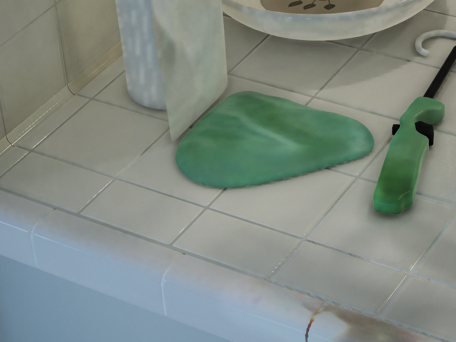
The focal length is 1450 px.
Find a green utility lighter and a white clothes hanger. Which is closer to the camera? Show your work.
Green utility lighter: pixel (391, 196), depth ~ 140.5 cm
White clothes hanger: pixel (424, 51), depth ~ 163.8 cm
Depths: 140.5 < 163.8
Closer: green utility lighter
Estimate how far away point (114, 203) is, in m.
1.464
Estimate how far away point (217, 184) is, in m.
1.469
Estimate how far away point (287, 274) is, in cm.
135.2
